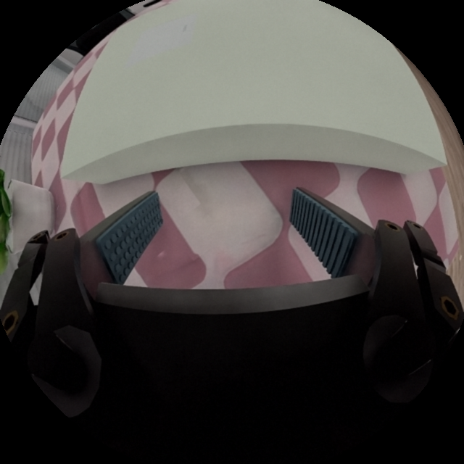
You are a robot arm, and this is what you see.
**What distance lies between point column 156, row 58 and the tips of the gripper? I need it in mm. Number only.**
124

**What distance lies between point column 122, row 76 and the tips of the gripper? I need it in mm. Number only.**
134

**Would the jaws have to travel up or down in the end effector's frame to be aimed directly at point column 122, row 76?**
up

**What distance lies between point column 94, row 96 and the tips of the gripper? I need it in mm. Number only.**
152

